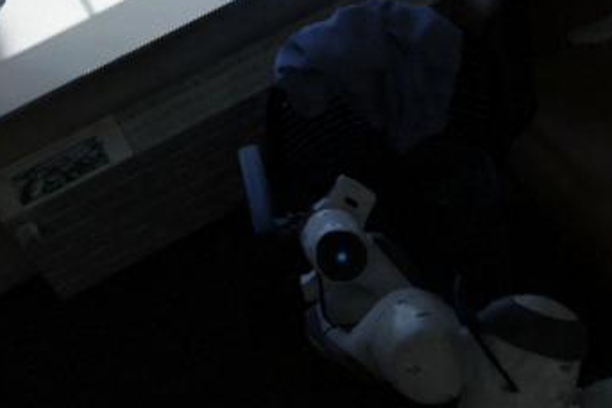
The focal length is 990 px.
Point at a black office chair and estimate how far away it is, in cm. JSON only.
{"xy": [260, 169], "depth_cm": 187.9}
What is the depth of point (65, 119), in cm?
207.5
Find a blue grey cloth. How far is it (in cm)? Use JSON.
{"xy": [408, 92], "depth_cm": 182.2}
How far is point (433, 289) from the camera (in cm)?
202.7
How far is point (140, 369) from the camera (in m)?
2.490
